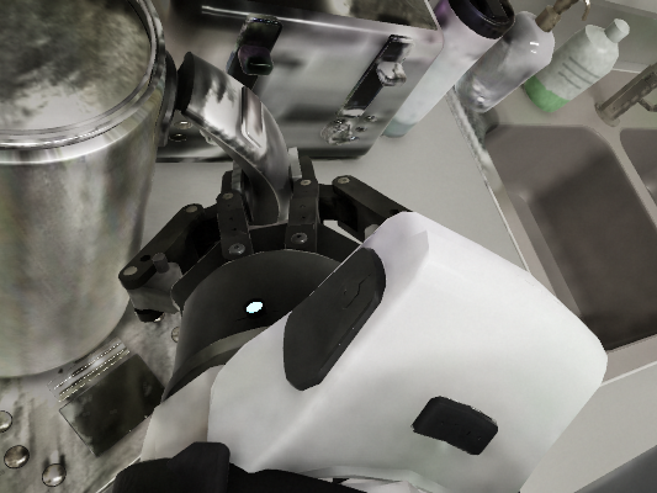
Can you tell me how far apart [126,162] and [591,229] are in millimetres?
884

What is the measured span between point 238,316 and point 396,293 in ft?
0.229

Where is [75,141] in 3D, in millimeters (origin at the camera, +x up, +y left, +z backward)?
(36, 87, -181)

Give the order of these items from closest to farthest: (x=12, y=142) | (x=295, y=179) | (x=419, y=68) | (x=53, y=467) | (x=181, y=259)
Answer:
(x=12, y=142) < (x=181, y=259) < (x=295, y=179) < (x=53, y=467) < (x=419, y=68)

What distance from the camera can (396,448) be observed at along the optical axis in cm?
11.1

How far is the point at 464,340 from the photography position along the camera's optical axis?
0.106 m

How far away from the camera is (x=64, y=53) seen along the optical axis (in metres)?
0.188

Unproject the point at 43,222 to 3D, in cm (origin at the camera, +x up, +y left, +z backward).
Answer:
(0.9, 10.7, -20.0)

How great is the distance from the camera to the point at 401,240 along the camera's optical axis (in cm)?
10.6

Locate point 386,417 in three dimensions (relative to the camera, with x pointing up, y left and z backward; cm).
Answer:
(-3.4, -1.2, -10.8)

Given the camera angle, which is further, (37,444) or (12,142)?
(37,444)

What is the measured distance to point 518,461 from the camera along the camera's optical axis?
0.413 ft

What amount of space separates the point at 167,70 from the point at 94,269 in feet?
0.334

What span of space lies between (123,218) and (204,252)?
4.0 centimetres

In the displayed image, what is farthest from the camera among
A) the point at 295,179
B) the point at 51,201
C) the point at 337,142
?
the point at 337,142

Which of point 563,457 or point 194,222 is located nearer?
point 194,222

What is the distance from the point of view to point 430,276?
9.9 cm

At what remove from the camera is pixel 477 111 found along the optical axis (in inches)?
29.38

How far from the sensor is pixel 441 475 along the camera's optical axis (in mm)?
119

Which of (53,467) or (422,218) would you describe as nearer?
(422,218)

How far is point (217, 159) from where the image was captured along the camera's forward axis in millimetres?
505
